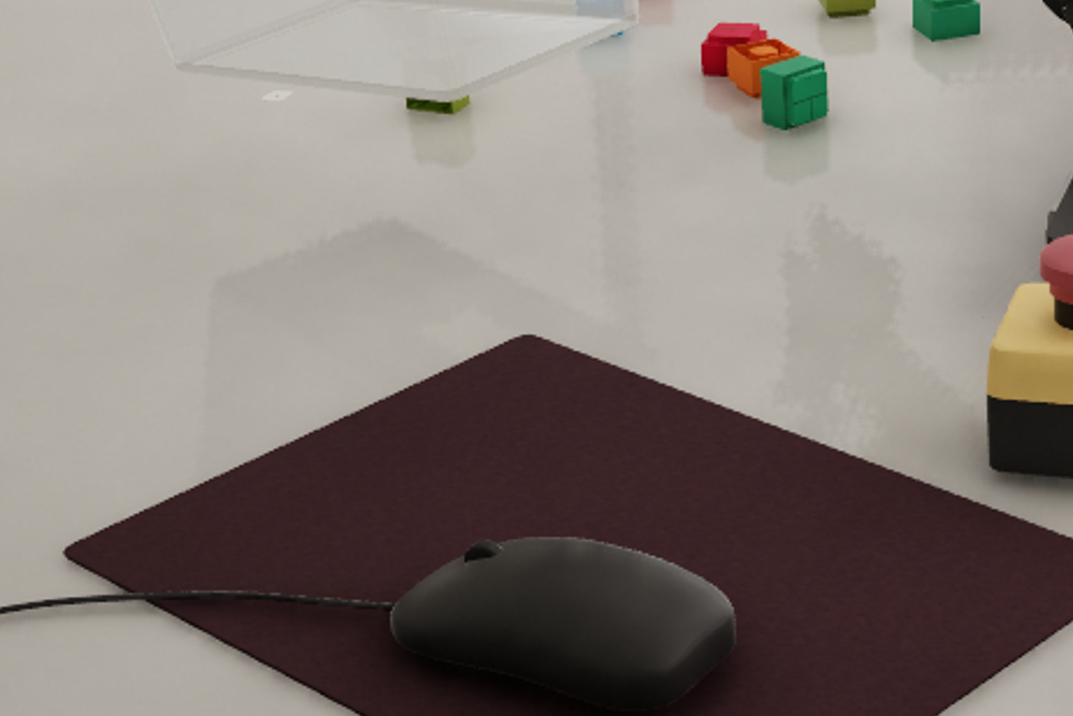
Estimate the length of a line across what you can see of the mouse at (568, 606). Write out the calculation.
Actual size ≈ 5.8 cm
Edge pixels: (546, 687), (588, 539)
Apparent size = sqrt((588 - 546)^2 + (687 - 539)^2) = 154 px
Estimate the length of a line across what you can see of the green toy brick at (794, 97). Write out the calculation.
Actual size ≈ 4.0 cm
Edge pixels: (792, 58), (796, 127)
Apparent size = sqrt((796 - 792)^2 + (127 - 58)^2) = 69 px
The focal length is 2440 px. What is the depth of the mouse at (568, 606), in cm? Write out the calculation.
Distance = focal length * actual size / apparent size = 2440 * 5.8 / 154 = 91.9 cm
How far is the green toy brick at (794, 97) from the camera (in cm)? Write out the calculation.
Distance = focal length * actual size / apparent size = 2440 * 4.0 / 69 = 141.4 cm
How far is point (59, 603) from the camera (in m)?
0.942
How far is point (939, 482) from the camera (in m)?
0.998
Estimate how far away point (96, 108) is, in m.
1.461
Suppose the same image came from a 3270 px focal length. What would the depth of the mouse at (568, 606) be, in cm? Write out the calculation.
Distance = focal length * actual size / apparent size = 3270 * 5.8 / 154 = 123.2 cm
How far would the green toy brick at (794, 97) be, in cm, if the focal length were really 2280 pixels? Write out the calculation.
Distance = focal length * actual size / apparent size = 2280 * 4.0 / 69 = 132.2 cm
